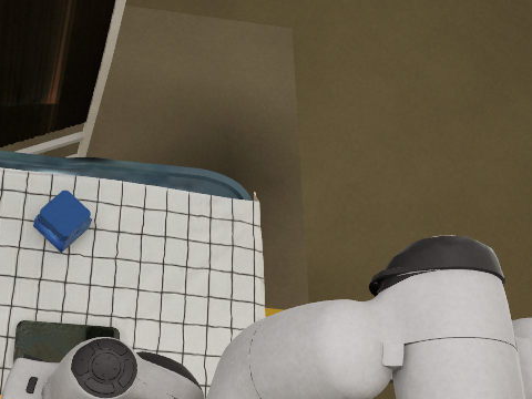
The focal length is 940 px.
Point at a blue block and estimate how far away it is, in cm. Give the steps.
Pixel: (59, 228)
Edges: (45, 238), (80, 202)
Apparent size = √((80 - 45)² + (238 - 202)²) = 50 px
Real size ≈ 8.0 cm
Depth = focal length · real size / apparent size = 940 · 8.0 / 50 = 150.4 cm
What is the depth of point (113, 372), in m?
1.02
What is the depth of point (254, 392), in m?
0.88
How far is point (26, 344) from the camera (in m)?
1.38
